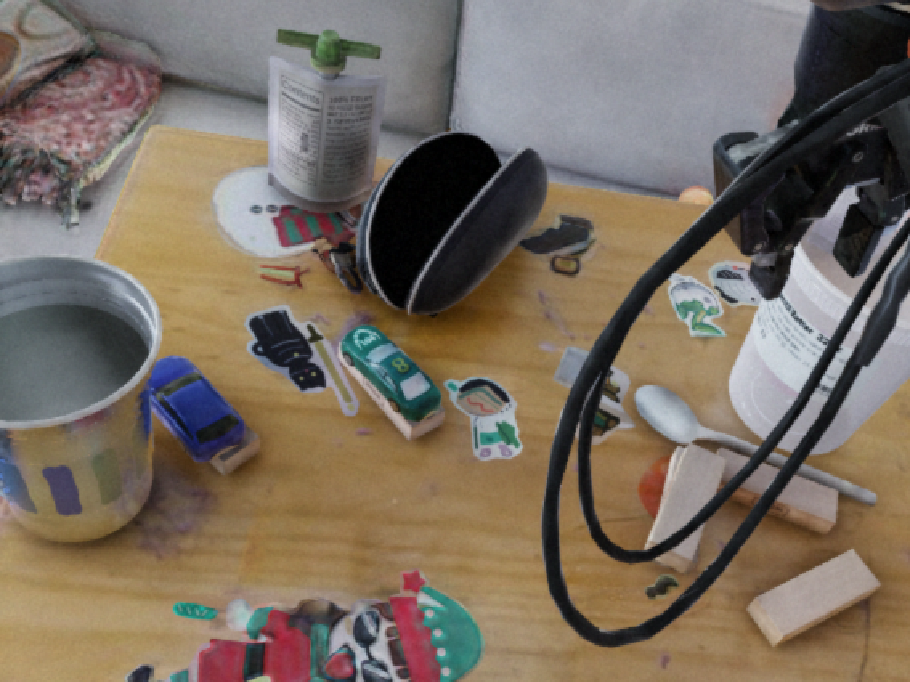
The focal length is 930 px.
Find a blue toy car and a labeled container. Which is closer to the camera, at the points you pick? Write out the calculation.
Blue toy car: pixel (177, 395), depth: about 48.7 cm
Labeled container: pixel (315, 150), depth: about 61.3 cm
Comparison: 48.7 < 61.3
Closer to the camera: blue toy car
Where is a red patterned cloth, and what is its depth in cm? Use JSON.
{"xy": [113, 106], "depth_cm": 143.7}
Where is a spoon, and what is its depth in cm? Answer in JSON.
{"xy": [654, 411], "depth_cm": 58.0}
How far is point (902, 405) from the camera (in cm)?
63.8
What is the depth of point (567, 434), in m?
0.225
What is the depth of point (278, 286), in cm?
60.0
